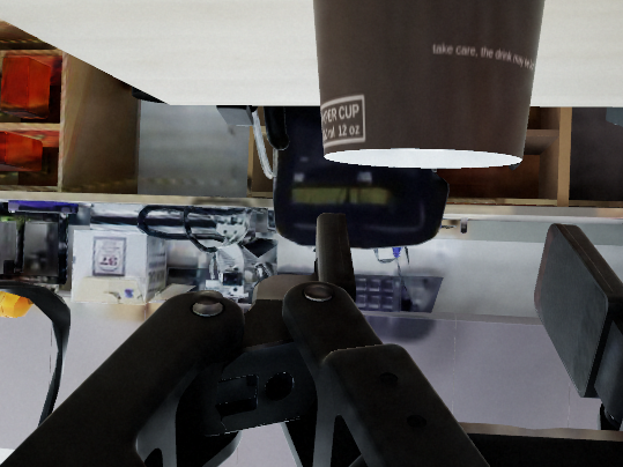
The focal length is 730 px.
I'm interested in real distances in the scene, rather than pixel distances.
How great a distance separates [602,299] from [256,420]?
67mm

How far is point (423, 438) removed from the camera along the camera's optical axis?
86 mm

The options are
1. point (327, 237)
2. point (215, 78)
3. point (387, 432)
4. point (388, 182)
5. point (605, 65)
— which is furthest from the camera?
point (388, 182)

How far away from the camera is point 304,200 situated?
196.5 centimetres

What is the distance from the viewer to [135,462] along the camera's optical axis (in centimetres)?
8.6

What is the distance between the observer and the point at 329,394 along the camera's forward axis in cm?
10.1

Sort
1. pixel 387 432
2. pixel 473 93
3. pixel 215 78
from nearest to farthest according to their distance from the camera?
pixel 387 432, pixel 473 93, pixel 215 78

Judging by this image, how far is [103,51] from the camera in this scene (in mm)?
694

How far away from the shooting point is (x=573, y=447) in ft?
0.313

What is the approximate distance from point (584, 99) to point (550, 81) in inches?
4.28

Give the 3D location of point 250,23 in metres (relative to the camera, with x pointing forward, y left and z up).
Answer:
(0.586, 0.049, 0.169)

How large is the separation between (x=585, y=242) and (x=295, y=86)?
0.689m

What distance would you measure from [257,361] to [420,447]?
40 millimetres

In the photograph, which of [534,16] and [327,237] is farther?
[534,16]

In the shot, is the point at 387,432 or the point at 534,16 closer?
the point at 387,432

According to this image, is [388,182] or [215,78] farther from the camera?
[388,182]

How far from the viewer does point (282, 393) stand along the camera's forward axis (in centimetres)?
12.3

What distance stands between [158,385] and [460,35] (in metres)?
0.139

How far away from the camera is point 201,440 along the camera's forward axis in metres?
0.123

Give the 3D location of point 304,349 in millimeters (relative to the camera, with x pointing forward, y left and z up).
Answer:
(112, 1, -18)

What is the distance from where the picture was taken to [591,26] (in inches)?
22.05

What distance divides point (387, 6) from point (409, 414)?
0.141 m

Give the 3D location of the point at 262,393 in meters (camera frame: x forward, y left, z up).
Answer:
(0.121, 0.008, -0.027)
